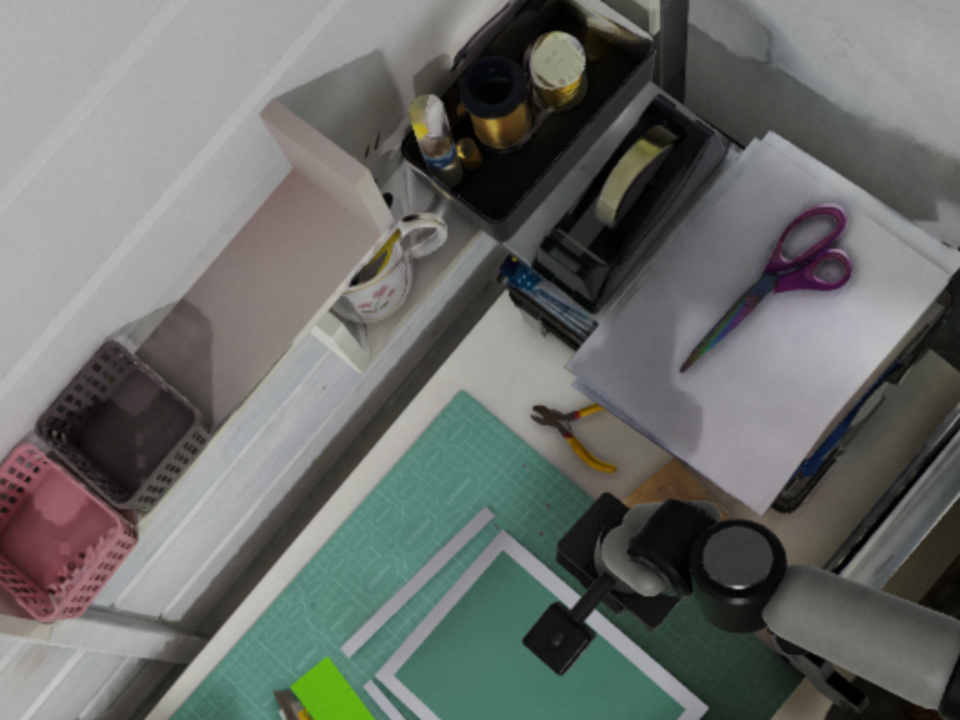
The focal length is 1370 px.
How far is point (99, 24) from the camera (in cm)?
77.7
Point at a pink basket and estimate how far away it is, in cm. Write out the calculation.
Pixel: (59, 568)
Edge pixels: (2, 588), (85, 485)
Span in the image = √((85 − 2)² + (588 − 485)²) = 132 px
Physical span ≈ 9.4 cm
Distance = focal length × physical span ÷ span in the image = 1370 × 9.4 ÷ 132 = 97.6 cm
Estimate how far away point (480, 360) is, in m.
1.468
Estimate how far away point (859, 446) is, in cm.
137.5
